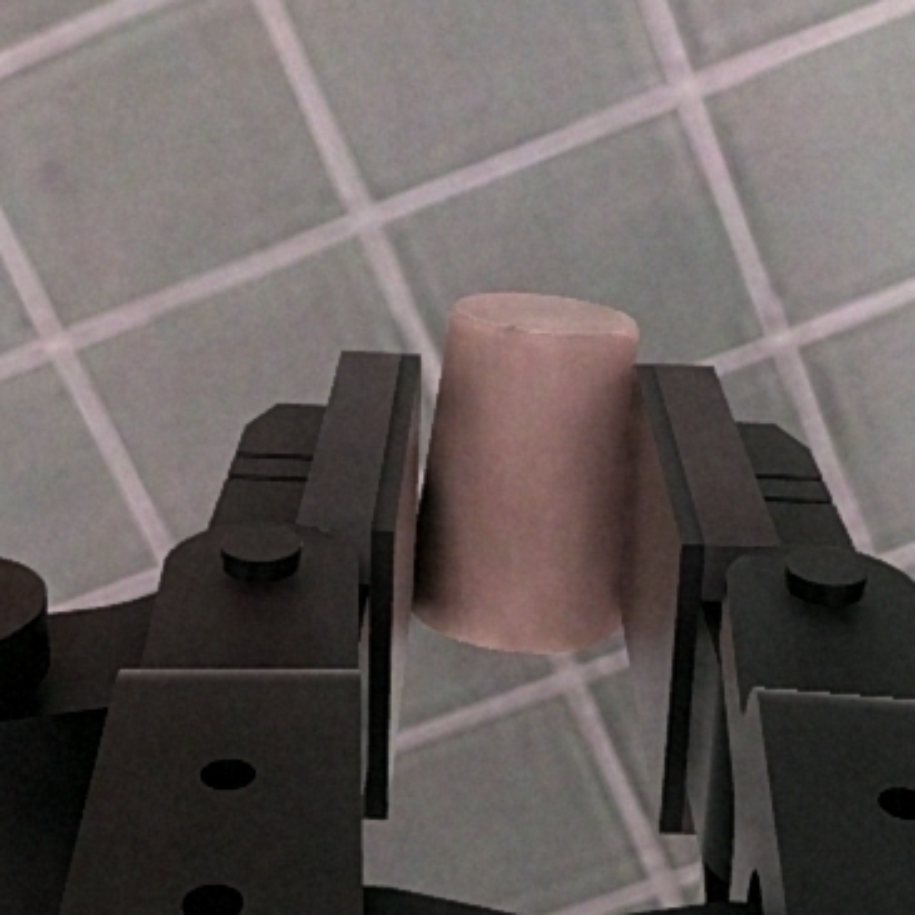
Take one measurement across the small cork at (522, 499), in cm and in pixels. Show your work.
Real span ≈ 3.0 cm
Endpoints: (513, 651), (535, 293)
Span in pixels = √((535 − 513)² + (651 − 293)²) = 359 px
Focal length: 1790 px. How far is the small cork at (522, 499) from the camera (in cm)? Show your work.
Distance from the camera = focal length × real span / span in pixels = 1790 × 3.0 / 359 = 15.0 cm
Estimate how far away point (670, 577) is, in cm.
12.2
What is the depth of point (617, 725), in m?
0.273
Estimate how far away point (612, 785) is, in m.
0.276
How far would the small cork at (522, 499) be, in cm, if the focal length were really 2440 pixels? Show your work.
Distance from the camera = focal length × real span / span in pixels = 2440 × 3.0 / 359 = 20.4 cm
